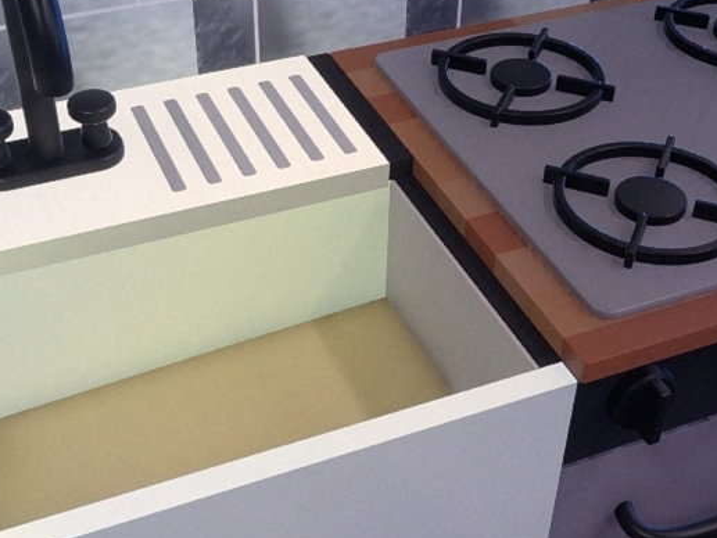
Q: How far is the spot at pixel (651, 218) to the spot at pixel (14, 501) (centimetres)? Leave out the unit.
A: 32.1
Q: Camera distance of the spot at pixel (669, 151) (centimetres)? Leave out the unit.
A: 56.1
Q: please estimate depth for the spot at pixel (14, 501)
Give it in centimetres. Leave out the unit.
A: 53.3
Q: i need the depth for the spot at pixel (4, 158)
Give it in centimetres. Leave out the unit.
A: 55.0
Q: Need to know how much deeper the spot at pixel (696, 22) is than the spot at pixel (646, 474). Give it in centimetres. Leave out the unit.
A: 11.1
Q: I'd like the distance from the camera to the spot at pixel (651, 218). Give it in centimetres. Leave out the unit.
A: 52.5
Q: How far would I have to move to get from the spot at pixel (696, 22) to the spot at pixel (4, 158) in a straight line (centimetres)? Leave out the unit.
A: 40.2
